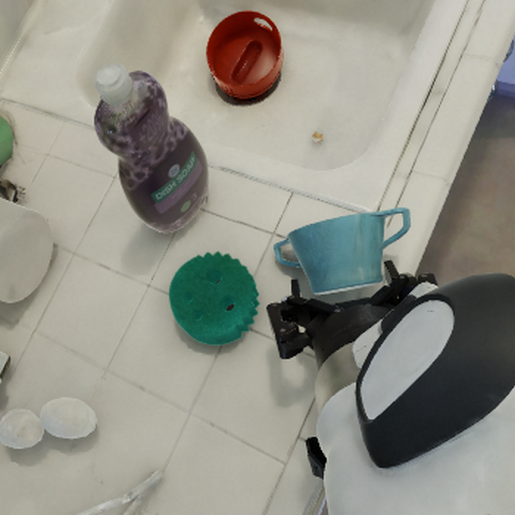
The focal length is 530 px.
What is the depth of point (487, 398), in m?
0.221
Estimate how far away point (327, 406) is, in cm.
34.5
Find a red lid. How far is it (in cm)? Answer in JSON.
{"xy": [247, 62], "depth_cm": 92.2}
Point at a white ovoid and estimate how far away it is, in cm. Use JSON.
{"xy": [59, 424], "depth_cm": 54.4}
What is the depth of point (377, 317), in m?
0.407
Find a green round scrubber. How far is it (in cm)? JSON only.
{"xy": [196, 308], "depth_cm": 56.6}
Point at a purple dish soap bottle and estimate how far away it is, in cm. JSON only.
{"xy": [164, 177], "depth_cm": 53.2}
